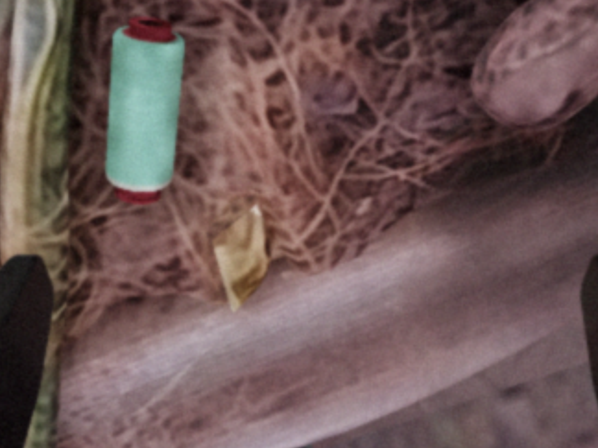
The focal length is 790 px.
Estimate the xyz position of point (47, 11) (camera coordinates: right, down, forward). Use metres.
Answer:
(-0.070, -0.060, 0.223)

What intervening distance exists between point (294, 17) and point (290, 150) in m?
0.04

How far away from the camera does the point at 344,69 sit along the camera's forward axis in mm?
224

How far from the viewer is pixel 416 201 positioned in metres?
0.25

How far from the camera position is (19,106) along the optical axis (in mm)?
235

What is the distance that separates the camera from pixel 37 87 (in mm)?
231

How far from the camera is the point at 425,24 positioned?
0.706ft

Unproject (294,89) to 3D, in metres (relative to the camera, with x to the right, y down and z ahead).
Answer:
(-0.001, -0.039, 0.228)

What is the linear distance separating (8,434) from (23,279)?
0.073 feet

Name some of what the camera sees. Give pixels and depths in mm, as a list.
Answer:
- green thread spool [133,67]: 220 mm

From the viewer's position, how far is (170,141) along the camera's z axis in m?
0.24

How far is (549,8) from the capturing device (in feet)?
0.64

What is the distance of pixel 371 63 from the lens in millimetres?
222
